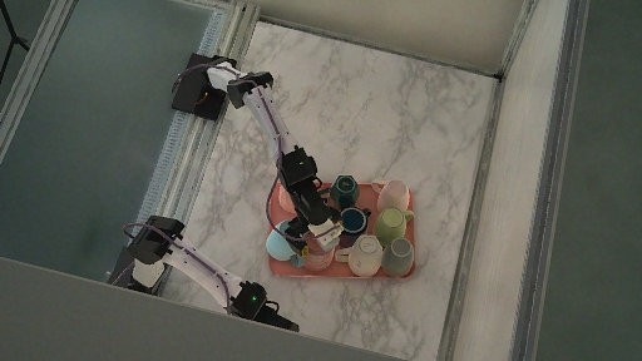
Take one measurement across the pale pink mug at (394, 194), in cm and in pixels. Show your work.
Real span ≈ 8.0 cm
Edges: (378, 196), (408, 194)
Apparent span = √((408 - 378)² + (196 - 194)²) = 30 px
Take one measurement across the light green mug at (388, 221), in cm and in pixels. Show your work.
Real span ≈ 7.5 cm
Edges: (378, 216), (404, 229)
Apparent span = √((404 - 378)² + (229 - 216)²) = 29 px
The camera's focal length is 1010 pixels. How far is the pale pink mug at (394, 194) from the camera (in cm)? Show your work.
Distance from the camera = focal length · real span / apparent span = 1010 · 8.0 / 30 = 269.3 cm
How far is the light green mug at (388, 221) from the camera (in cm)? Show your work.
Distance from the camera = focal length · real span / apparent span = 1010 · 7.5 / 29 = 261.2 cm
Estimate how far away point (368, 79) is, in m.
2.856
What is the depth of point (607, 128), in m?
3.753
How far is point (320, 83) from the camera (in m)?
2.841
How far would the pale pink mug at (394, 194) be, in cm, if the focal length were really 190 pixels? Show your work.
Distance from the camera = focal length · real span / apparent span = 190 · 8.0 / 30 = 50.7 cm
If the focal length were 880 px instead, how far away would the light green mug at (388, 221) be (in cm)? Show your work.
Distance from the camera = focal length · real span / apparent span = 880 · 7.5 / 29 = 227.6 cm
